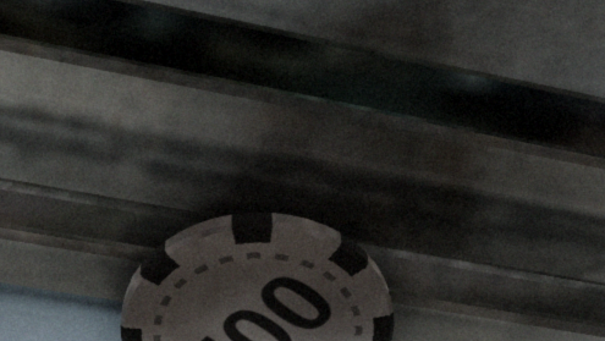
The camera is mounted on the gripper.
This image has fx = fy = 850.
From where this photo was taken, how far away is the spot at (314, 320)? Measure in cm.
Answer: Roughly 12.3 centimetres.
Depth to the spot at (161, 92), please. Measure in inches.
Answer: That's 4.4 inches.
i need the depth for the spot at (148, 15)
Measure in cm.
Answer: Maybe 11.1 centimetres.
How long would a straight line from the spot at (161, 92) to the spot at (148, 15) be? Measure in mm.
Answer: roughly 10 millimetres
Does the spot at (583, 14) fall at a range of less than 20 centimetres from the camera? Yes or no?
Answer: Yes.
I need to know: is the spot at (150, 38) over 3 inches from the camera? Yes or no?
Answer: Yes.
